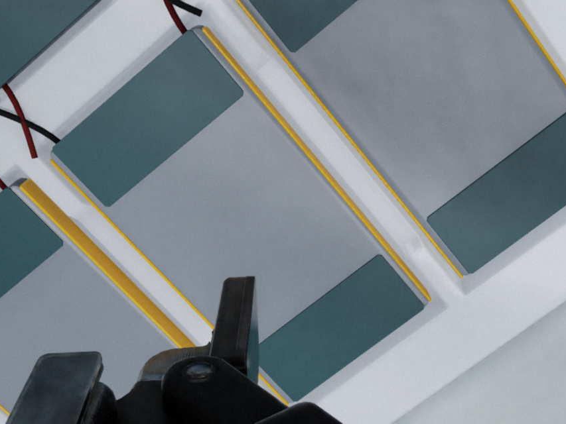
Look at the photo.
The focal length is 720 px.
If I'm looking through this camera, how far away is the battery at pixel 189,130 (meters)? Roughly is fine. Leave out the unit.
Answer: 0.22
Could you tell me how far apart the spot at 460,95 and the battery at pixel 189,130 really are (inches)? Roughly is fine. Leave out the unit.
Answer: 3
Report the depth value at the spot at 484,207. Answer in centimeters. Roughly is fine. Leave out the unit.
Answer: 23
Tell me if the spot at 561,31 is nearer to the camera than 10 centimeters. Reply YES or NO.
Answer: NO.
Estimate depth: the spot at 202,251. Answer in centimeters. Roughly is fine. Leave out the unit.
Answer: 23
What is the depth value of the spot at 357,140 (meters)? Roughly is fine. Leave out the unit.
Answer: 0.22
